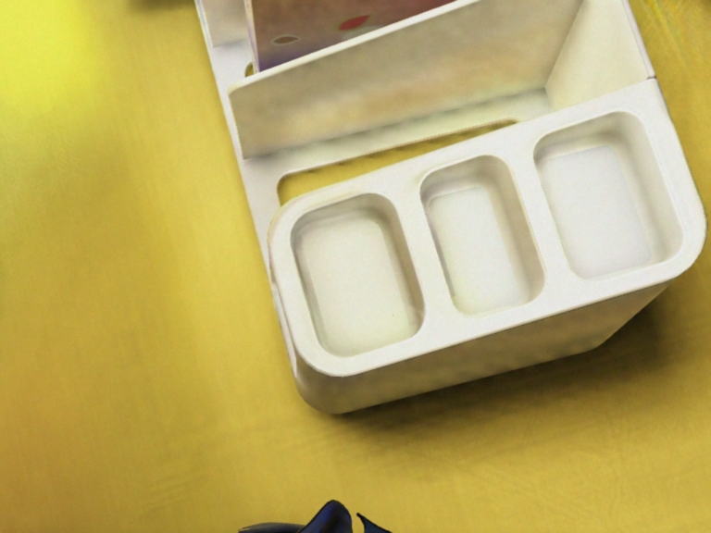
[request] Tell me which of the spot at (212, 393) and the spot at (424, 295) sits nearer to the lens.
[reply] The spot at (424, 295)
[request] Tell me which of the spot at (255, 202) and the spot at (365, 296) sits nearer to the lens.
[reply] The spot at (365, 296)
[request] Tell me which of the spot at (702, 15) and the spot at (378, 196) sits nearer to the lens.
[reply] The spot at (378, 196)
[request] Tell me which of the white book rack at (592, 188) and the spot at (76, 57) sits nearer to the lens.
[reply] The white book rack at (592, 188)
